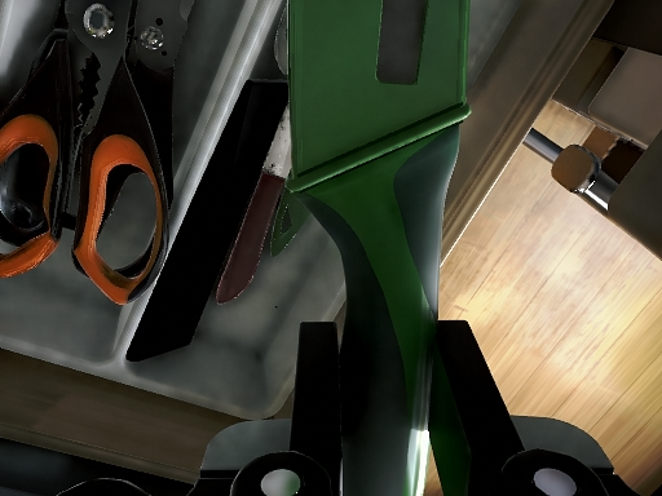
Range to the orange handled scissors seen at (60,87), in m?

0.242 metres

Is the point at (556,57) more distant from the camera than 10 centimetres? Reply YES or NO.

YES

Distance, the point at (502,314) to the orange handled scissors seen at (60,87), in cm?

121.5 centimetres

